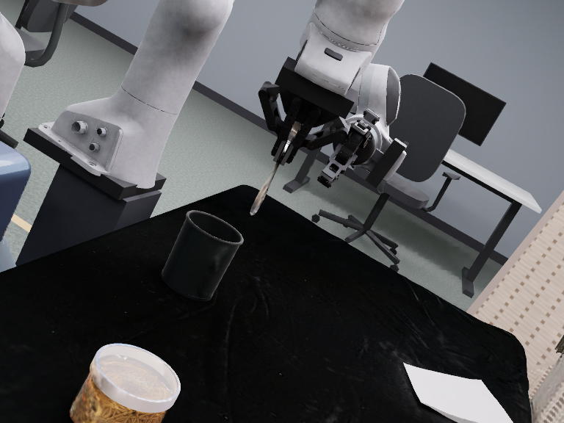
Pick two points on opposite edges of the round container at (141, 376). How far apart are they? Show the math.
Real size ≈ 8.3 cm
Edges: (94, 357), (176, 398)
Apparent size = √((176 - 94)² + (398 - 357)²) = 92 px
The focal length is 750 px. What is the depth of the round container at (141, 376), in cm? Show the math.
Depth = focal length · real size / apparent size = 750 · 8.3 / 92 = 67.7 cm
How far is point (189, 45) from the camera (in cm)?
120.4
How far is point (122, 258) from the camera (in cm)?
104.8
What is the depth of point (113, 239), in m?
1.090
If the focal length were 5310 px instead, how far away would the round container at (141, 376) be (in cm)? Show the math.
Depth = focal length · real size / apparent size = 5310 · 8.3 / 92 = 479.1 cm
